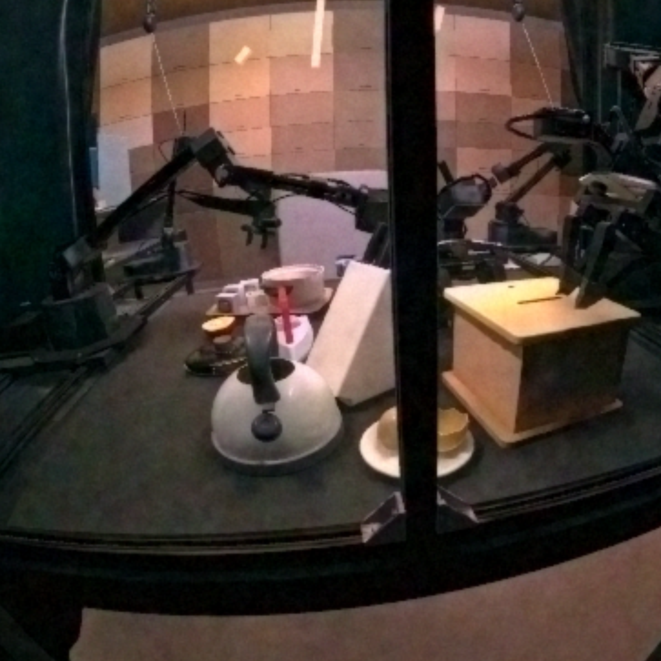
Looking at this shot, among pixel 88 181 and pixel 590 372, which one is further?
pixel 88 181

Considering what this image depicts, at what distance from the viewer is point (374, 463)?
33.9 cm

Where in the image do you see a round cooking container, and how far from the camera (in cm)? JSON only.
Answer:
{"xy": [295, 286], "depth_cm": 74.0}

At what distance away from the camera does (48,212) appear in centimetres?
74.7

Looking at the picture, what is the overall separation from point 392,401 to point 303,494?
6.33 inches

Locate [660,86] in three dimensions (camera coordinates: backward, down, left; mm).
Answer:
(-264, -232, -286)

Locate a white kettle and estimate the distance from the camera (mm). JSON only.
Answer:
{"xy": [277, 412], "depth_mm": 349}

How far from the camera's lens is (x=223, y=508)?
320 mm

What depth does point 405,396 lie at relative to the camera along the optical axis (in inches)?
8.44

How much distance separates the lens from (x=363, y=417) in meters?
0.426

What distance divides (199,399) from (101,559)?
0.814ft

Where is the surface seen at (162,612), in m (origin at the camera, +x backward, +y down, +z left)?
(-0.309, 0.243, 0.162)

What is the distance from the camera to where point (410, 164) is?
18.0 cm

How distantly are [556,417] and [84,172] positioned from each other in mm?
1036

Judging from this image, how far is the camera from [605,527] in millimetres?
255

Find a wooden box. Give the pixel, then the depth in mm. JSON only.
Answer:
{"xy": [554, 372], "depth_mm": 336}

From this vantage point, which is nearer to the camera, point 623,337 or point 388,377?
point 623,337

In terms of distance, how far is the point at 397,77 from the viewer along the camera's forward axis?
0.527 feet

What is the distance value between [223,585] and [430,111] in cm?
30.4

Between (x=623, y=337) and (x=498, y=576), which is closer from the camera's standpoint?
(x=498, y=576)
